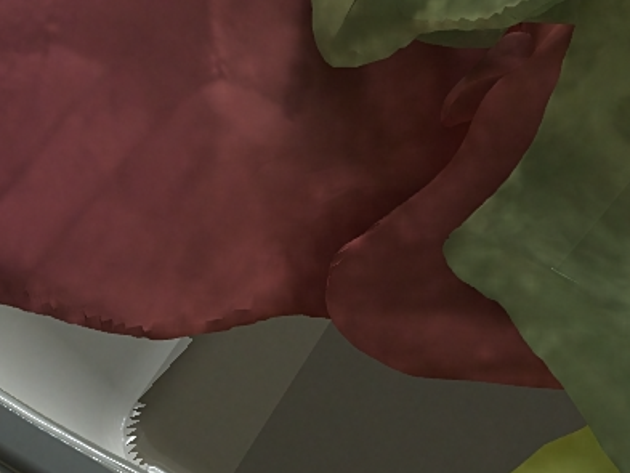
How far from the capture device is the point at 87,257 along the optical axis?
0.876 ft

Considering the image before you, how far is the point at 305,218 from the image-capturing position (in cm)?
28.6

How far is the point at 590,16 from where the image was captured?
9.17 inches

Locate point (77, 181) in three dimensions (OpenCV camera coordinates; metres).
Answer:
(-0.051, -0.012, 0.270)

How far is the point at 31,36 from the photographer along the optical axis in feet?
0.899

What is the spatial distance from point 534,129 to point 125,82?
91mm

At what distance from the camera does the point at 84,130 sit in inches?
10.71

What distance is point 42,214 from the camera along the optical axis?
267 mm

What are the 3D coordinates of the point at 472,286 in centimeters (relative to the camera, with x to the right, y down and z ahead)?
(3.5, 1.1, 27.1)

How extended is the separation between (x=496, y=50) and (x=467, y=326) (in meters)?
0.077

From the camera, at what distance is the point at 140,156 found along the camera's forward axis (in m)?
0.275

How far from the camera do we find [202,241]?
276mm

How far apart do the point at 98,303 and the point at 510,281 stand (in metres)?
0.088

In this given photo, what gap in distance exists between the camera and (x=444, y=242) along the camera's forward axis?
269 mm

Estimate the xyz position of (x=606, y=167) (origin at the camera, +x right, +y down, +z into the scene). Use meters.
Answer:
(0.055, -0.013, 0.228)
